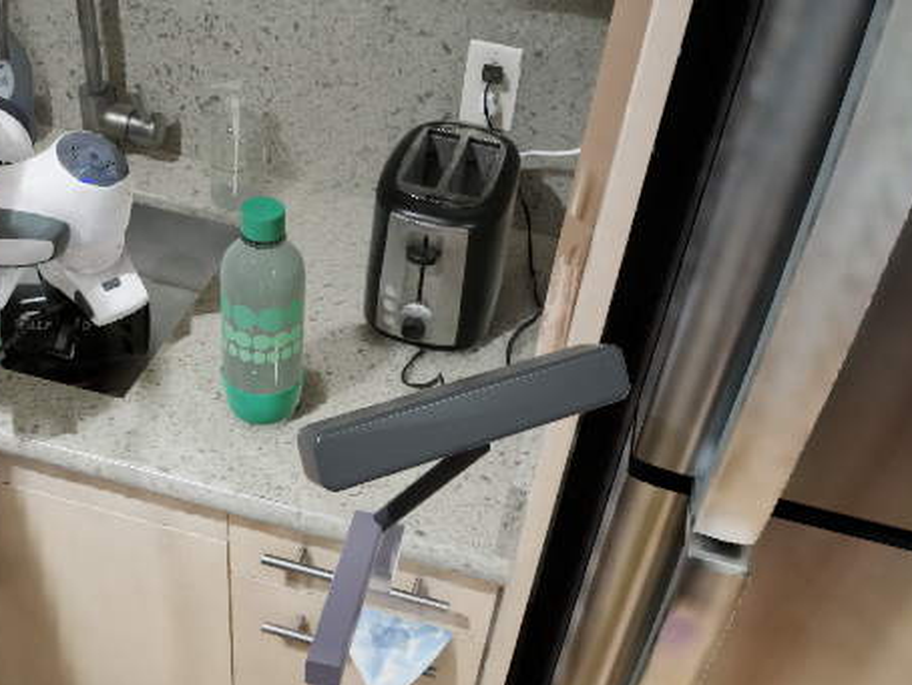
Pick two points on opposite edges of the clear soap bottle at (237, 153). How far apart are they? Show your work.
True size ≈ 13.4 cm
Opposite edges: (237, 115), (237, 210)
Apparent size = 210 - 115 = 95 px
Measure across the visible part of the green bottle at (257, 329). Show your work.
True size ≈ 8.2 cm
Opposite edges: (221, 329), (302, 329)
Apparent size = 302 - 221 = 81 px
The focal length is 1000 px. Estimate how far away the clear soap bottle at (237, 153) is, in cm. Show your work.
Distance = focal length · true size / apparent size = 1000 · 13.4 / 95 = 141.1 cm
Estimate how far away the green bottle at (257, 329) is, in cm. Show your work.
Distance = focal length · true size / apparent size = 1000 · 8.2 / 81 = 101.2 cm
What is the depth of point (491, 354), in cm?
122.4
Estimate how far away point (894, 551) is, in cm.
64.1
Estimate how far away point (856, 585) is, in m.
0.667
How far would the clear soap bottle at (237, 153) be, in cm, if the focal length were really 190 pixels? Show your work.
Distance = focal length · true size / apparent size = 190 · 13.4 / 95 = 26.8 cm
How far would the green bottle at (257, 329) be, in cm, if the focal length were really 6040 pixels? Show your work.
Distance = focal length · true size / apparent size = 6040 · 8.2 / 81 = 611.5 cm
